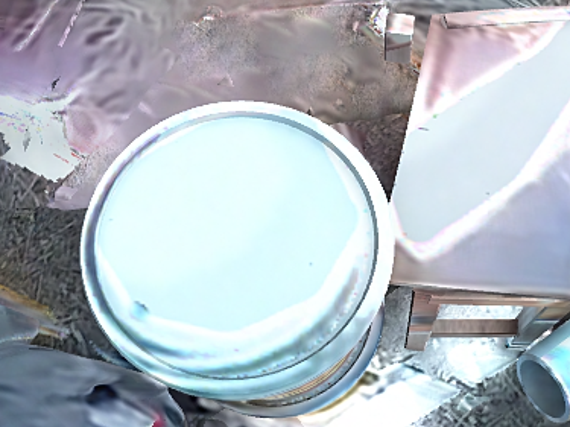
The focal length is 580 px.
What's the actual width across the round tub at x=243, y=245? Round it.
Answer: 19 cm.
